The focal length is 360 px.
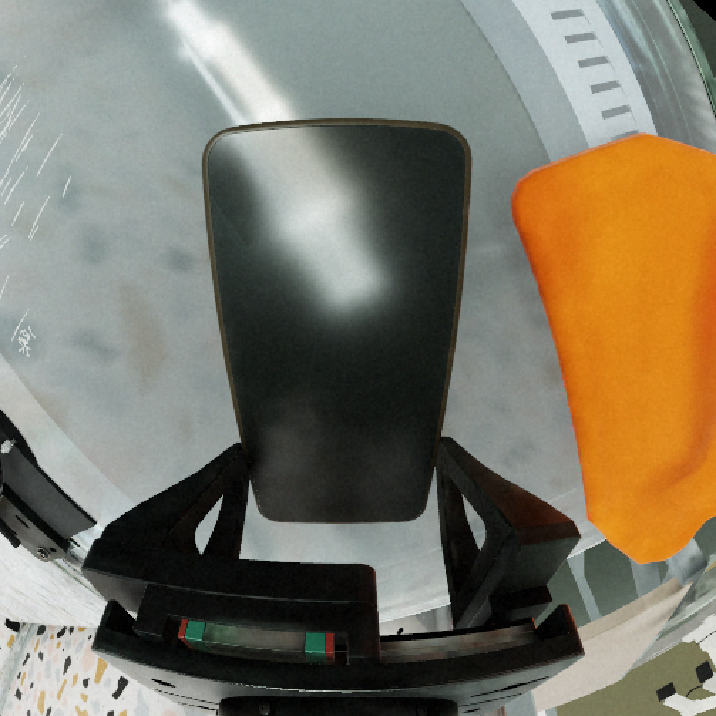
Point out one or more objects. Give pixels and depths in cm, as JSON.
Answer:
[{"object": "orange cloth", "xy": [702, 392], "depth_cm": 14.0}, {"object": "phone", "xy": [362, 265], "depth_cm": 10.3}]

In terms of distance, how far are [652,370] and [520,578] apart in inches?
4.89

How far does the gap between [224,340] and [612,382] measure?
0.519ft

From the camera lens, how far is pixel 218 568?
6.1cm

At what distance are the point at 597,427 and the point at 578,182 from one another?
107mm

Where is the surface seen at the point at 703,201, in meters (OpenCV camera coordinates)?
(0.151, -0.074, 0.098)

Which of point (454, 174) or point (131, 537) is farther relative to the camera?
point (454, 174)

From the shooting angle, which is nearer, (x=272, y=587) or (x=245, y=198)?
(x=272, y=587)

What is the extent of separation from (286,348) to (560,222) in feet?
0.328

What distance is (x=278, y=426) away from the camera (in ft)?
0.417

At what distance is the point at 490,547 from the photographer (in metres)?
0.083

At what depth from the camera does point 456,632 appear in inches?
2.63

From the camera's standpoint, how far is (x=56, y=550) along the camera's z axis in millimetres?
187

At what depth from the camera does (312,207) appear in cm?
9.5

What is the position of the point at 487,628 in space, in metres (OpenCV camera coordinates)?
(0.033, 0.065, 0.067)

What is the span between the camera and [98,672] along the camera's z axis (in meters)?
0.307

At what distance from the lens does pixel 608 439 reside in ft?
0.485

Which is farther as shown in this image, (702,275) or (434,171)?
(702,275)
